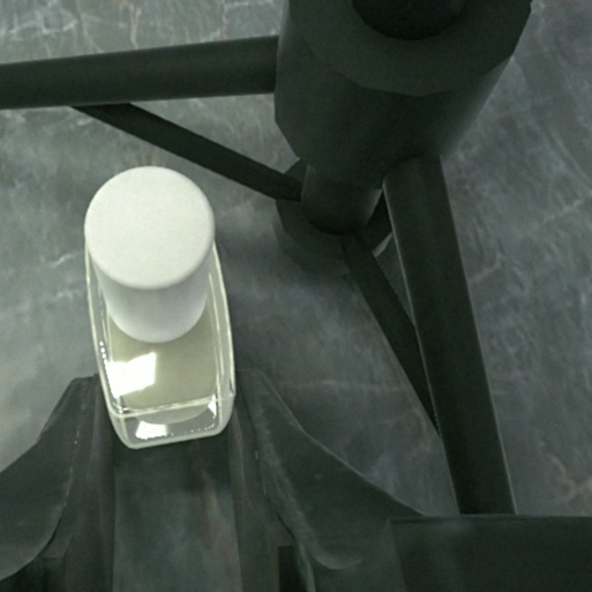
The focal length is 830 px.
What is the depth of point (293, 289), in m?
0.163
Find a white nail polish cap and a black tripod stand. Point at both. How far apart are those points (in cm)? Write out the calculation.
White nail polish cap: at (171, 234), depth ≈ 9.8 cm
Black tripod stand: at (410, 75), depth ≈ 9.3 cm
Gap in the image plane ≈ 3.2 cm
Depth gap = 9.8 − 9.3 = 0.5 cm
Distance = √(gap in the image plane² + depth gap²) = √(3.2² + 0.5²) = 3.2 cm
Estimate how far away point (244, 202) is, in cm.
16.9
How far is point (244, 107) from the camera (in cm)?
17.6
